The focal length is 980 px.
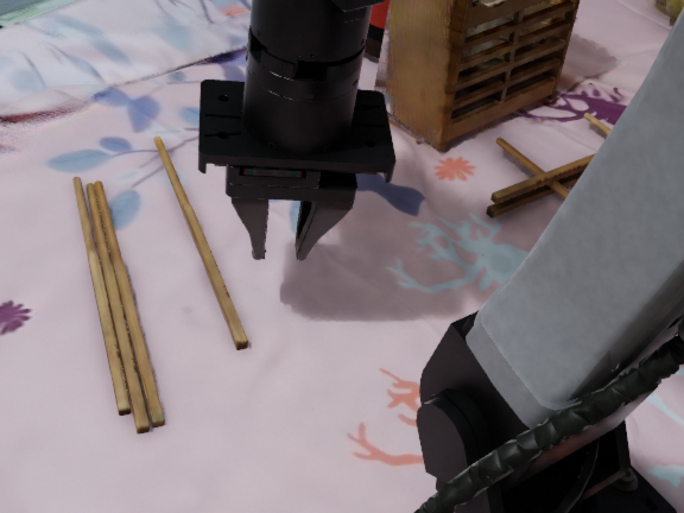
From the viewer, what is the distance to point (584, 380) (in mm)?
349

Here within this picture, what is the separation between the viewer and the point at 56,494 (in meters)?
0.50

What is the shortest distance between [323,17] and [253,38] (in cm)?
4.6

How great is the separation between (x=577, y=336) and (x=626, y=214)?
56 mm

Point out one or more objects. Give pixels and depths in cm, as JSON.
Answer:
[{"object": "long thin wooden stick", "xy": [233, 325], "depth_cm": 59.1}]

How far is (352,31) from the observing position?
453 millimetres

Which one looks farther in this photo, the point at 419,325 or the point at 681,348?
the point at 419,325

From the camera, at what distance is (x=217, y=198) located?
2.255 feet

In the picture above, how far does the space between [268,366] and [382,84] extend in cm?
29.9

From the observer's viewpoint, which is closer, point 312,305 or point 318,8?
point 318,8

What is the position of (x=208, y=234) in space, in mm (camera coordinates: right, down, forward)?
(-89, -15, 658)

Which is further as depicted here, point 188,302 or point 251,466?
point 188,302

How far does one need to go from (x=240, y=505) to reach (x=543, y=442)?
0.21 metres

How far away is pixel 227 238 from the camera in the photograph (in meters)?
0.66

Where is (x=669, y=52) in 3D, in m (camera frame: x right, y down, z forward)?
(0.091, -0.057, 0.272)

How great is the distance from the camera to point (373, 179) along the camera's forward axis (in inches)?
28.53

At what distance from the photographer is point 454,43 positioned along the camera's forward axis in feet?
2.33

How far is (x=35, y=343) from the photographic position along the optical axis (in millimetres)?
572
